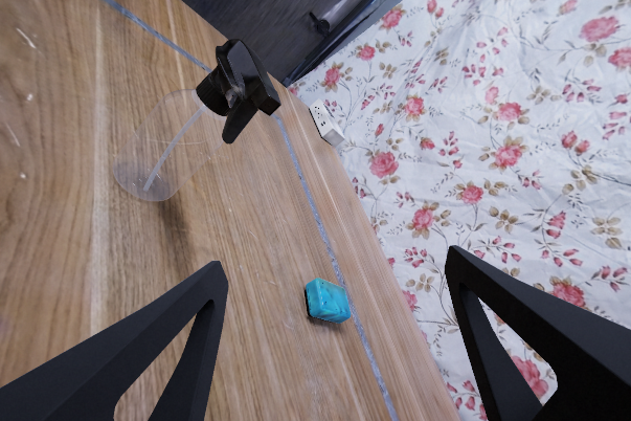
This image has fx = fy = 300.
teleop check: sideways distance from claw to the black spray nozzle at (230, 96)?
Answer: About 3.1 inches to the left, I think.
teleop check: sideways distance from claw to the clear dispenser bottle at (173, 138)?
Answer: About 5.3 inches to the left, I think.
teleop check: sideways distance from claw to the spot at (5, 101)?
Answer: About 10.6 inches to the left, I think.
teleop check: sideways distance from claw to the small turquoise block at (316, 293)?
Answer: About 1.1 inches to the left, I think.
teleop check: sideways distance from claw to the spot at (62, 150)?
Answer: About 9.4 inches to the left, I think.
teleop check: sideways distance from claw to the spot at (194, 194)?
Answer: About 6.6 inches to the left, I think.
